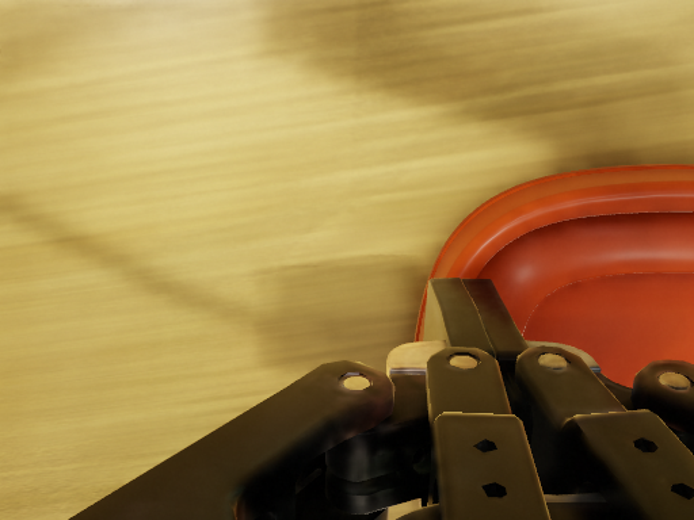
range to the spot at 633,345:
19 cm.
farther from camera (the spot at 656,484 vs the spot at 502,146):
The spot at 502,146.
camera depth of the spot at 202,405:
20 cm.
